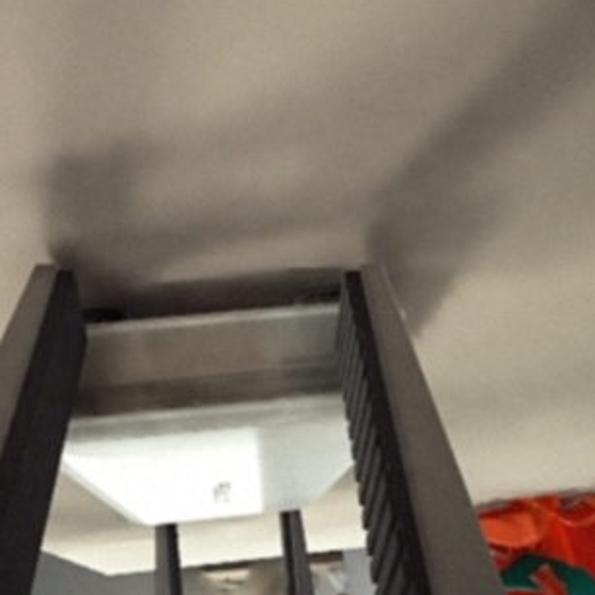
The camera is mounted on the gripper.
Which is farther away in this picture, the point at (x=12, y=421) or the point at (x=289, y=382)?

The point at (x=289, y=382).

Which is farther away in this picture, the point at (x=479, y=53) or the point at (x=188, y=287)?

The point at (x=188, y=287).

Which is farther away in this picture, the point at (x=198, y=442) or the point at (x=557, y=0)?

The point at (x=198, y=442).

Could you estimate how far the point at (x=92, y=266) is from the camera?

Around 13.4 centimetres.

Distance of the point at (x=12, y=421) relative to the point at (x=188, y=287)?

Around 5.8 centimetres.

